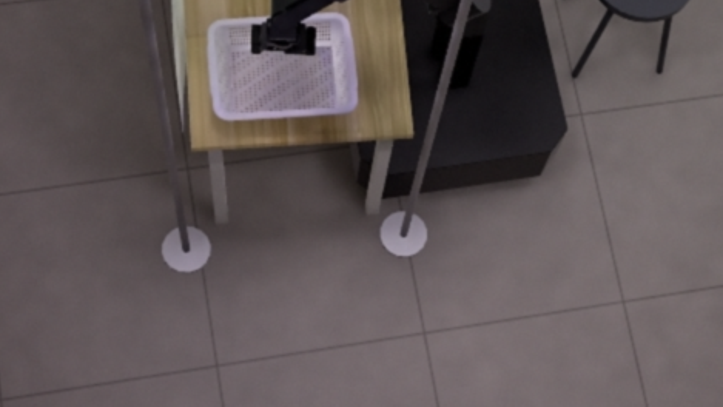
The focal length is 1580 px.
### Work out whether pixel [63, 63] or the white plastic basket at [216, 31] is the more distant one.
Pixel [63, 63]

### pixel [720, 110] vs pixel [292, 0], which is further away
Pixel [720, 110]

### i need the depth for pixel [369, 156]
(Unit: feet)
15 feet

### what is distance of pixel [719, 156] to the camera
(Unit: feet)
16 feet

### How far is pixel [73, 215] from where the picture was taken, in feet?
15 feet

